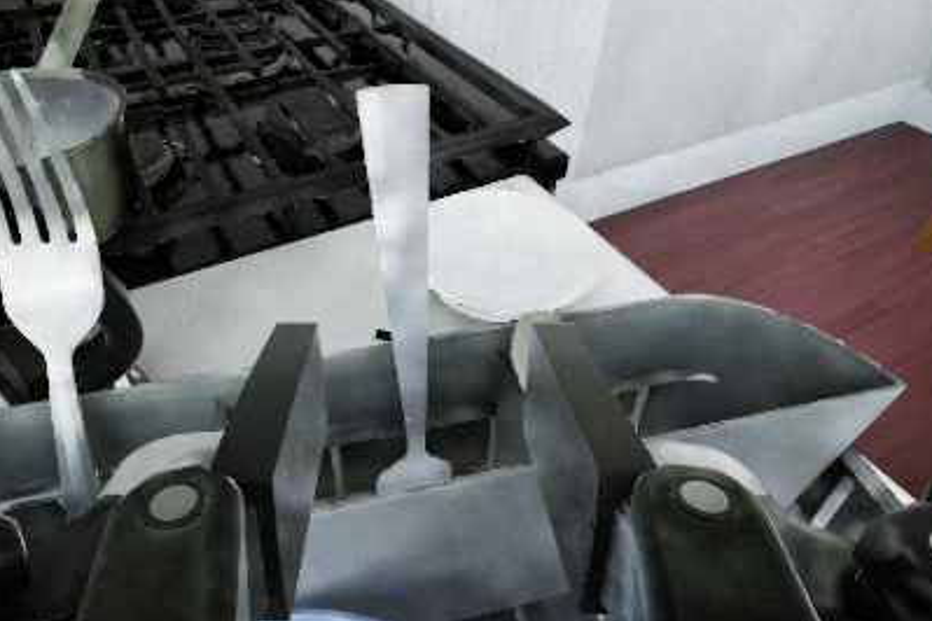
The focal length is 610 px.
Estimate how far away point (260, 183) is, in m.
0.60
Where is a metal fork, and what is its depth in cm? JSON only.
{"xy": [31, 278], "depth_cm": 16.8}
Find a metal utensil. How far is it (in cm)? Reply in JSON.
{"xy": [388, 157], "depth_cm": 16.5}
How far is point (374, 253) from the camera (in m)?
0.47
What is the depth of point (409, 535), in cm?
17.0
